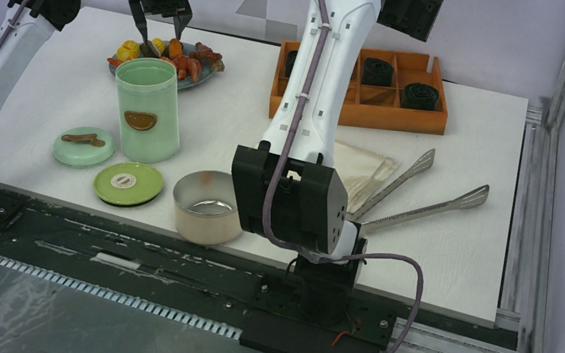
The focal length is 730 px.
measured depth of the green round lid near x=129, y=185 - 4.0ft
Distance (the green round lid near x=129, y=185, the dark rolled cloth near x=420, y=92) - 2.0ft
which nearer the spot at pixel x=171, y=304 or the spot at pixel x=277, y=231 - the spot at pixel x=277, y=231
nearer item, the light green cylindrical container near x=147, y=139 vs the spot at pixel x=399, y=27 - the spot at pixel x=399, y=27
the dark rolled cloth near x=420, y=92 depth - 4.7ft
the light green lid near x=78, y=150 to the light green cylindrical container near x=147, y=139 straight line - 0.4ft
